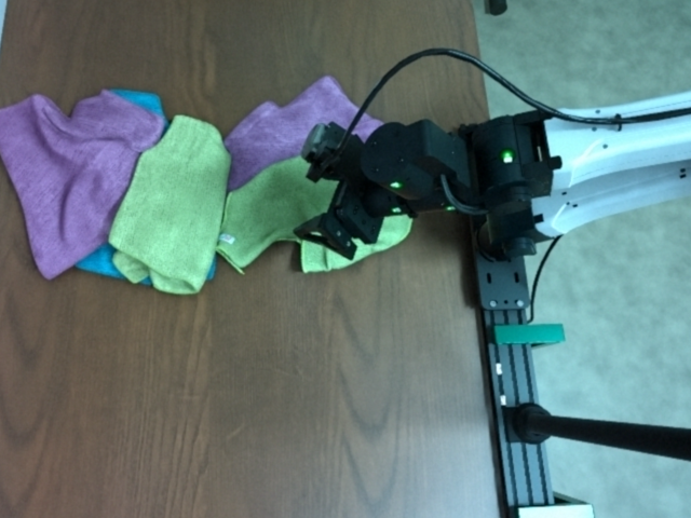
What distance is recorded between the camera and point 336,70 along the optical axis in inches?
33.51

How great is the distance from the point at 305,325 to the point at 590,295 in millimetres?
1148

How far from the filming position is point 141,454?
664 mm

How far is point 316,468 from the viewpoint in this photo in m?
0.677

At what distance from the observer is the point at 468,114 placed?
0.846 metres

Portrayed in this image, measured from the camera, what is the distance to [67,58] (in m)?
0.820

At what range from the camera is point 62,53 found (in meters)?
0.822

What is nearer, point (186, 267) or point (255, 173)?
point (186, 267)

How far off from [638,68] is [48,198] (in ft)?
6.209

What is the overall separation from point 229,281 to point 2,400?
338 millimetres

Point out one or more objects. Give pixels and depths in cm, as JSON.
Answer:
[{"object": "green cloth", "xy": [177, 198], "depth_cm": 72.0}, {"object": "purple cloth", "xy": [63, 159], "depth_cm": 73.5}]

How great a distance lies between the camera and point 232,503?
2.155 ft

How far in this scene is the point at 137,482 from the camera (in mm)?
654

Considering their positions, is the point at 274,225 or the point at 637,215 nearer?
the point at 274,225

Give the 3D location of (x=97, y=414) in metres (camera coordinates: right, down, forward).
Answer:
(-0.333, 0.209, 0.673)

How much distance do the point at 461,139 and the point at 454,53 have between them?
110 millimetres

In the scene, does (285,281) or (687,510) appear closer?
(285,281)

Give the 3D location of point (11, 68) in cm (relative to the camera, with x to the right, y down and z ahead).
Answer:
(-54.1, -30.9, 80.8)
